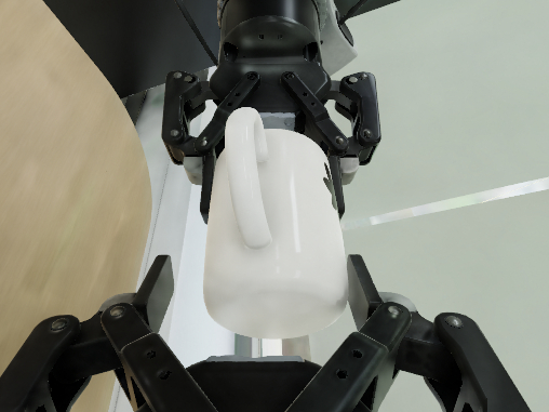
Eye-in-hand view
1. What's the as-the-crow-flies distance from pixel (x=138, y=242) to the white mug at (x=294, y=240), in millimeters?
469 mm
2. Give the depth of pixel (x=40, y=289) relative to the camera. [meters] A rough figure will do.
0.37 m
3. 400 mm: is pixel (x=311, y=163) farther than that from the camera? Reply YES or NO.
NO
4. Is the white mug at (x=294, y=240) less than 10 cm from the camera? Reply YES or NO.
NO
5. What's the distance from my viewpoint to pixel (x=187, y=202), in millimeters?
879 mm
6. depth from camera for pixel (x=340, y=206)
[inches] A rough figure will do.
7 in
